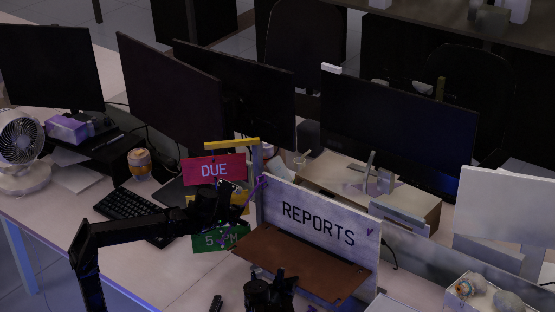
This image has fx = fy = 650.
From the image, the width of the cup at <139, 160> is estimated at 0.09m.
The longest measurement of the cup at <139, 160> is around 0.13m.
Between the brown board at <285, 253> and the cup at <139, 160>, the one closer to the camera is the brown board.
